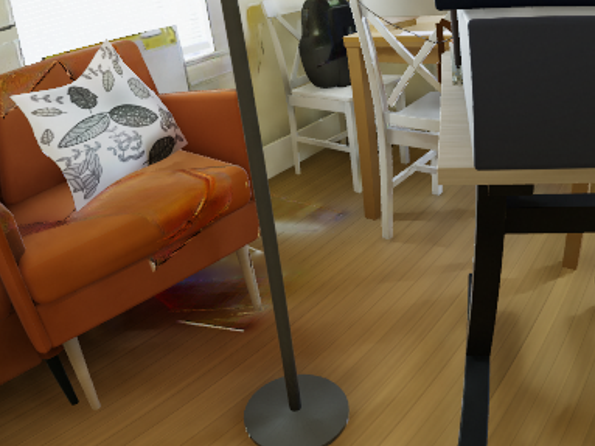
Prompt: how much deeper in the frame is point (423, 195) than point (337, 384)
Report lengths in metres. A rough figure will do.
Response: 0.9 m.

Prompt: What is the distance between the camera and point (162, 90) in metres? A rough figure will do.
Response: 1.9 m.

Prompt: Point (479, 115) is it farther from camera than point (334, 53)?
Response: No.

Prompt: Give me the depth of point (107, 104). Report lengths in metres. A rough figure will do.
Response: 1.2 m.

